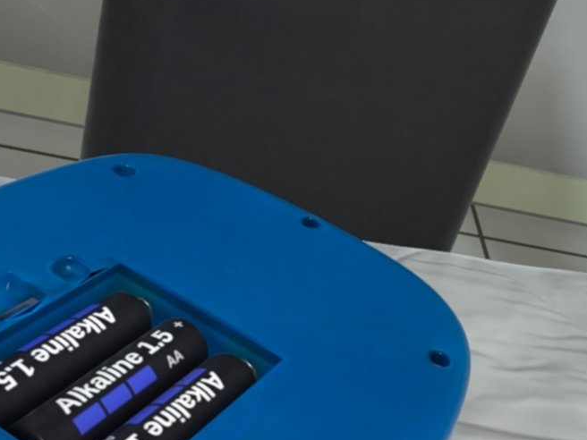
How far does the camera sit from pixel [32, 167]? Estimated at 138.0 centimetres.
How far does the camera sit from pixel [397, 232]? Estimated at 45.8 centimetres.
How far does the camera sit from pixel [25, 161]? Estimated at 138.7 centimetres.
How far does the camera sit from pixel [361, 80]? Estimated at 41.1 centimetres.
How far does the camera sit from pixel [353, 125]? Estimated at 42.4 centimetres.
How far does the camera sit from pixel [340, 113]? Estimated at 42.0 centimetres.
